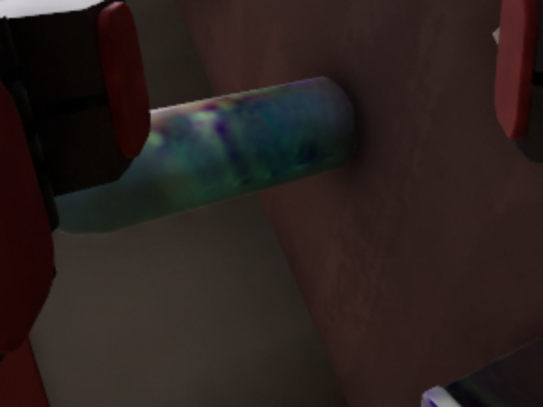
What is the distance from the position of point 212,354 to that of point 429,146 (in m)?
0.20

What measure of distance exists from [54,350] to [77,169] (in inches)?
9.47

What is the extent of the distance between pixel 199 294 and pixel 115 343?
0.185 feet

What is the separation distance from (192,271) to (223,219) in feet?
0.14

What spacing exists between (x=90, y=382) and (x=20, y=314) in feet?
0.92

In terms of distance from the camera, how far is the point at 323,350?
0.39m

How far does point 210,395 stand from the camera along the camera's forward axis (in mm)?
359

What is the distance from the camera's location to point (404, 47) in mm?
239

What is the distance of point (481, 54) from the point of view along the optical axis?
0.668 ft

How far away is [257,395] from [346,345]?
0.203 feet

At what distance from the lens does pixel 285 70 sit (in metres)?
0.34

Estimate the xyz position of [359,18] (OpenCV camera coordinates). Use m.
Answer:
(0.039, -0.080, 0.262)

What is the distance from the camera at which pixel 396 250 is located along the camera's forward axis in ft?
0.93

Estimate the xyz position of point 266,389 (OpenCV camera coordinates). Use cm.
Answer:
(-0.2, 11.3, 36.9)

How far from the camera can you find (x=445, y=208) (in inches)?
9.54

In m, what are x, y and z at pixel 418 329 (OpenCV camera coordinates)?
(0.070, 0.059, 0.283)

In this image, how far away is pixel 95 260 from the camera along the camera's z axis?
374 mm

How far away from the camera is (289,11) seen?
1.033 feet
